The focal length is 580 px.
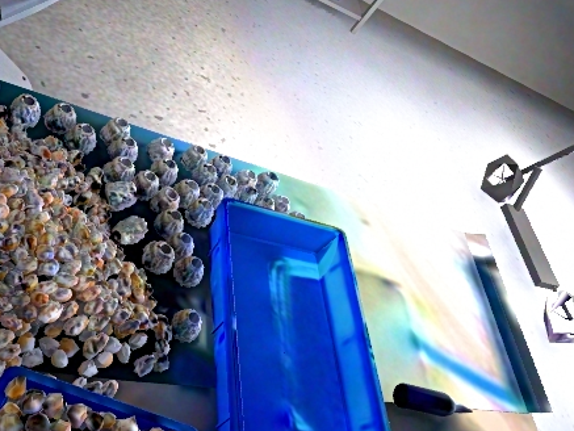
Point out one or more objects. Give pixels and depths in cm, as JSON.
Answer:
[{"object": "empty blue crate", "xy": [296, 365], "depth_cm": 82.8}]

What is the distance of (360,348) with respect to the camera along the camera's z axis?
0.841 m

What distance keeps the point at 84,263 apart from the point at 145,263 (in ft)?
0.370

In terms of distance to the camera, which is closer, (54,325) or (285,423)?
(54,325)

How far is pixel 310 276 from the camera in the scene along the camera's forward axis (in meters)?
0.940

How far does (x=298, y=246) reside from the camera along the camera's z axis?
95.2 centimetres

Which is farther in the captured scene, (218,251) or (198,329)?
(218,251)

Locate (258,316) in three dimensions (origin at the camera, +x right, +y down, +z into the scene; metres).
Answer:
(-0.042, 0.142, 0.838)

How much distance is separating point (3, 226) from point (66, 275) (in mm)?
84

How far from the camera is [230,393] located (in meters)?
0.688

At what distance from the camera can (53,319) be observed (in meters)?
0.613

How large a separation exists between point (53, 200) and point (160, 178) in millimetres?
184

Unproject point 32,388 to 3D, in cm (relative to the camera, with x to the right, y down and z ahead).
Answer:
(-24.9, 16.8, 57.3)

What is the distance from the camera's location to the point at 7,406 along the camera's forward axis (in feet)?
1.765

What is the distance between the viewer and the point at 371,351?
82.8 cm

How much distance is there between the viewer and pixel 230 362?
704 mm

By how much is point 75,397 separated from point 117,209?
28.1 centimetres
